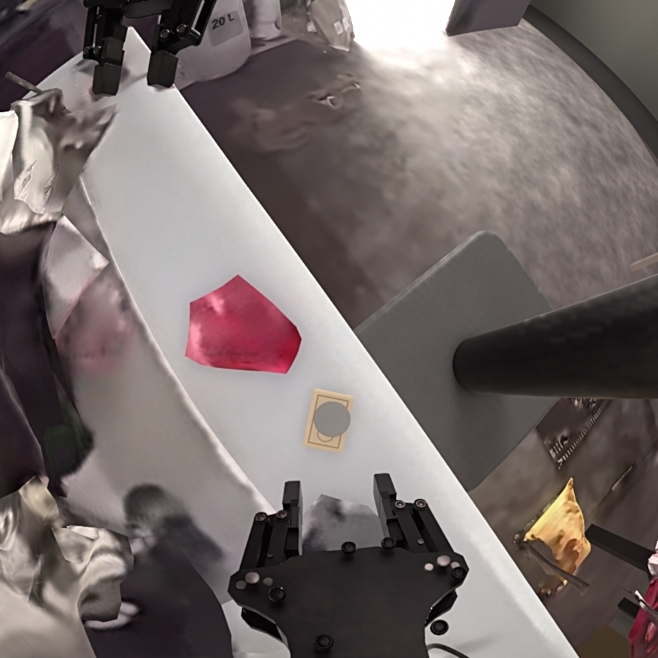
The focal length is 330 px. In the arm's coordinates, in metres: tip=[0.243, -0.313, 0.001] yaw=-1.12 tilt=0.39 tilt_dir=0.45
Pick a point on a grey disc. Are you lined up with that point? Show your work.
Grey disc: at (330, 426)
Going straight down, the gripper lands at: (334, 469)
Offset right in the image ≈ -0.001 m
Offset up in the image ≈ 0.032 m
Image right, in the arm's axes = (cos(yaw), sin(yaw)) = (cos(-1.12), sin(-1.12)) = (0.436, -0.900)
Image up, in the arm's axes = (-sin(yaw), cos(yaw)) = (0.900, 0.436)
Move = offset right × image right + offset up × image up = -0.001 × (0.436, -0.900) + 0.032 × (0.900, 0.436) = (0.028, 0.015) m
Goal = tip + move = (0.243, -0.313) + (0.028, 0.015) = (0.271, -0.298) m
Distance to move = √(0.028² + 0.015²) = 0.032 m
Lined up (within 0.02 m)? 0.032 ≥ 0.02, so no
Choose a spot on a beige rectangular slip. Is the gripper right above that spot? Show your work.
Beige rectangular slip: at (317, 400)
Going straight down, the gripper lands at: (334, 469)
Offset right in the image ≈ -0.008 m
Offset up in the image ≈ 0.048 m
Image right, in the arm's axes = (cos(yaw), sin(yaw)) = (cos(-1.12), sin(-1.12)) = (0.436, -0.900)
Image up, in the arm's axes = (-sin(yaw), cos(yaw)) = (0.900, 0.436)
Move = offset right × image right + offset up × image up = -0.008 × (0.436, -0.900) + 0.048 × (0.900, 0.436) = (0.040, 0.028) m
Goal = tip + move = (0.243, -0.313) + (0.040, 0.028) = (0.283, -0.285) m
Distance to move = √(0.040² + 0.028²) = 0.049 m
Lined up (within 0.02 m)? 0.049 ≥ 0.02, so no
